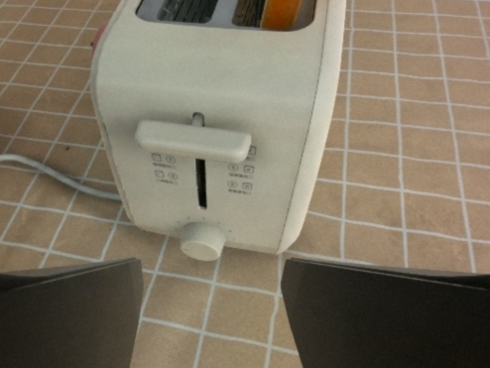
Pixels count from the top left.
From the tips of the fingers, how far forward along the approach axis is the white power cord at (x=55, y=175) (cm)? 21.7
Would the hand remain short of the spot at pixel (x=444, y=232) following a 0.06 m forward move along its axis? yes
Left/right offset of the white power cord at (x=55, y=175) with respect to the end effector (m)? 0.133 to the left
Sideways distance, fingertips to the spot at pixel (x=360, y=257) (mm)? 125 to the right
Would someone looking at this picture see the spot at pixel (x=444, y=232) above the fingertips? yes
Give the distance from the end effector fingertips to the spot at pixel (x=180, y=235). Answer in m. 0.169
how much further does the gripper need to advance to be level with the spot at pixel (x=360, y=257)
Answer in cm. 13.2
